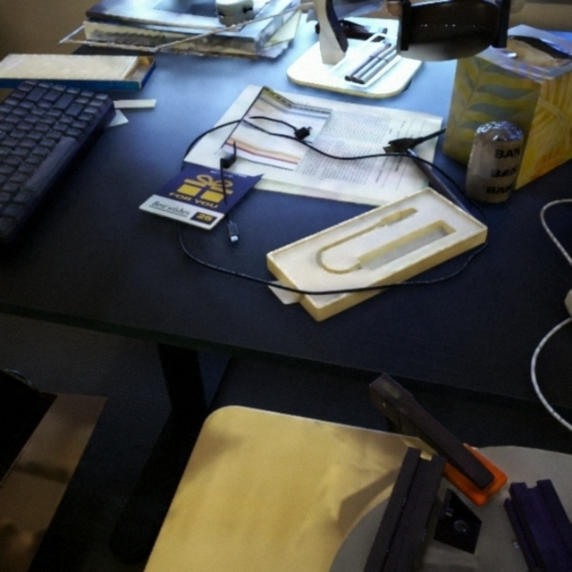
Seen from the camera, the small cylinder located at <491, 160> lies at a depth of 27 in.
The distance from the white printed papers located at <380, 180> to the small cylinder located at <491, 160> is 5 in.
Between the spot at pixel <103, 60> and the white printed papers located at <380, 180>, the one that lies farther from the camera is the spot at pixel <103, 60>.
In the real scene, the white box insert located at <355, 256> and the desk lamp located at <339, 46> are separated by 18 in, point to point.
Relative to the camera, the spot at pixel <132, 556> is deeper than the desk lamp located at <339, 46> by 7 in.
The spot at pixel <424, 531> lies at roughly 15 in from the camera.
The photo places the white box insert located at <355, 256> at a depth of 25 in.
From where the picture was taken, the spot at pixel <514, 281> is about 25 in away.
